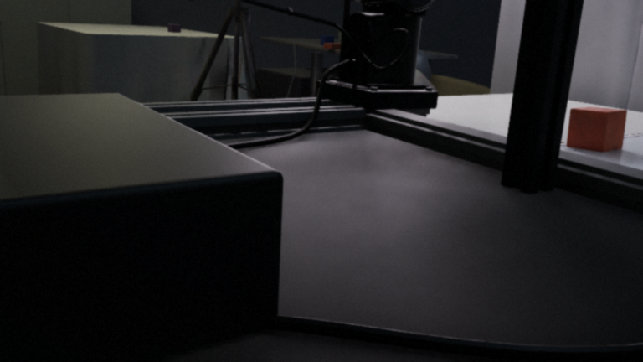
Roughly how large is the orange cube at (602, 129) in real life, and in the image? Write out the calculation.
Physical size ≈ 6.8 cm
Edge pixels: (568, 126), (624, 132)
Size in pixels = √((624 - 568)² + (132 - 126)²) = 56 px
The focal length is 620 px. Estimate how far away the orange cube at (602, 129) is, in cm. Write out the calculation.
Distance = focal length × physical size / size in pixels = 620 × 6.8 / 56 = 75.3 cm
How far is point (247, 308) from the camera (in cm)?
24.8
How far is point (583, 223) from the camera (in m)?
0.425
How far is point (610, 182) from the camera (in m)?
0.470
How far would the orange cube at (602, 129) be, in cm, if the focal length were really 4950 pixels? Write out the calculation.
Distance = focal length × physical size / size in pixels = 4950 × 6.8 / 56 = 601.1 cm
